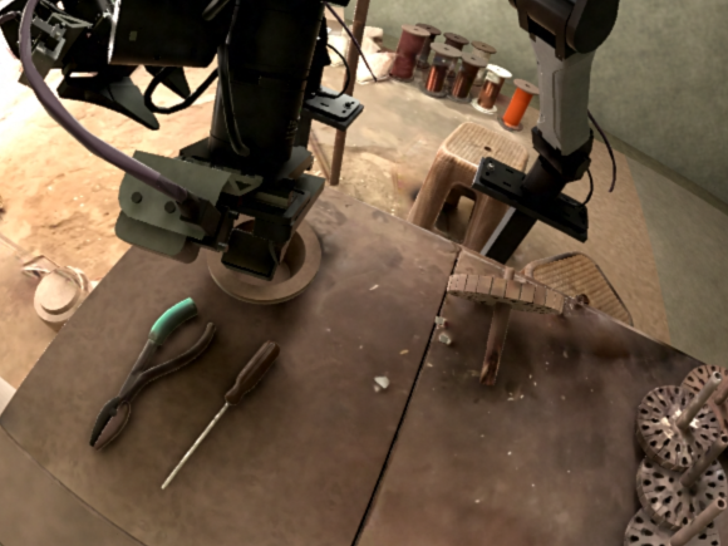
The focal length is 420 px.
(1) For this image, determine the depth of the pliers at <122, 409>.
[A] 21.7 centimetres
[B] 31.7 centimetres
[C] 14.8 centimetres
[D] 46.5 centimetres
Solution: B
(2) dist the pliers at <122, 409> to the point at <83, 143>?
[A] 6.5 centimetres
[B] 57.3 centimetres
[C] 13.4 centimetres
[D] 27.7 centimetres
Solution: D
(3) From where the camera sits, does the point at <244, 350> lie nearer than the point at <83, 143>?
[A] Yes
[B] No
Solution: B
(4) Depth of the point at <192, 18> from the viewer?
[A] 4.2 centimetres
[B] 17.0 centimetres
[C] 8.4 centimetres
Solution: B
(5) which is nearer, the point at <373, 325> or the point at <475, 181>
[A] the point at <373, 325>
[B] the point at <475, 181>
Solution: A
